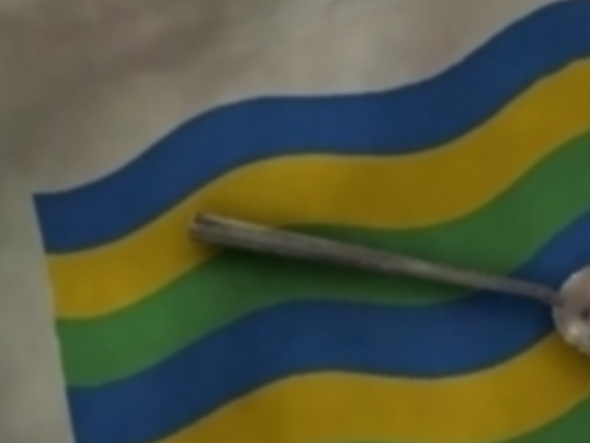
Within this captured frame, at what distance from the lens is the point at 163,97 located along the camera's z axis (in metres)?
0.542

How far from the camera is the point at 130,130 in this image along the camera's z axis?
0.540m

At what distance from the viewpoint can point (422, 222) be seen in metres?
0.503

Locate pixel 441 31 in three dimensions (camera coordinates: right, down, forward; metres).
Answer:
(0.045, -0.058, 0.529)

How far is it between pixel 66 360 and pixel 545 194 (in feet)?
0.483

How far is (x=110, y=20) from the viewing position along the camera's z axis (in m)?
0.549

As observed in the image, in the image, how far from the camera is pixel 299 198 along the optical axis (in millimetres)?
515

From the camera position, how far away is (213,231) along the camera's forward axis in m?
0.511

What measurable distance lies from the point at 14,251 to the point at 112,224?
0.104 ft

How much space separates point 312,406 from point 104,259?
0.079 m

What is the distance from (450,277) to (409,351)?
0.079 ft

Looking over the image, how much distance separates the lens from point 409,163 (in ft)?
1.675

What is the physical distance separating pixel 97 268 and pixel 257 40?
0.087 meters

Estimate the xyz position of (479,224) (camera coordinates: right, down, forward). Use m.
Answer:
(0.053, 0.001, 0.502)

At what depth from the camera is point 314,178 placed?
1.691 ft

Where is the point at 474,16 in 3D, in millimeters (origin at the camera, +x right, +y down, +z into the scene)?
(55, -63, 531)

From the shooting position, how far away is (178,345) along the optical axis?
504mm
